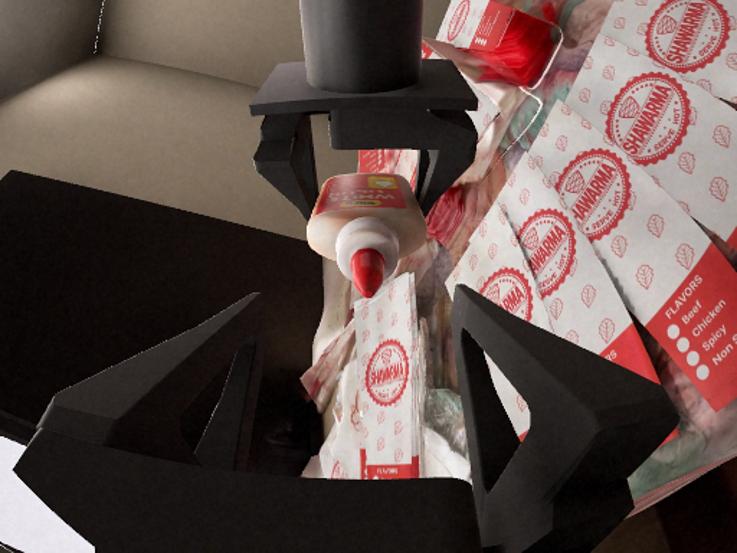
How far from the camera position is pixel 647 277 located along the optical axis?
18.7cm

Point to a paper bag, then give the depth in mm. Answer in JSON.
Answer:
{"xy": [642, 114], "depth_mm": 198}

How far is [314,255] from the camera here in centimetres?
108.7

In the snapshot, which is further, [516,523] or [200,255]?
[200,255]

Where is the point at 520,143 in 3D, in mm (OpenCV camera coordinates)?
(155, -136, 343)

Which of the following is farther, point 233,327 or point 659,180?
point 659,180

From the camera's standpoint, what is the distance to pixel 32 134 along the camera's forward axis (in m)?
1.03

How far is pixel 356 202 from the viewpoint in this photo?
0.639 feet

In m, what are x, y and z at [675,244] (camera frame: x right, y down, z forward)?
(0.184, -0.019, 0.170)

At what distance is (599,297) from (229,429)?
228 mm

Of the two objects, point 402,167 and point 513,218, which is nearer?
point 513,218

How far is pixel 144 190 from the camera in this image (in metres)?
1.10

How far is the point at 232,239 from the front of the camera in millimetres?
995

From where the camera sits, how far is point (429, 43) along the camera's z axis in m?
0.43

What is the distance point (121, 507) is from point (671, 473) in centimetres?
24.1

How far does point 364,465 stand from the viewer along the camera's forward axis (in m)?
0.40

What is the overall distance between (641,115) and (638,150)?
1.11 inches

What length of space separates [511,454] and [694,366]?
148 millimetres
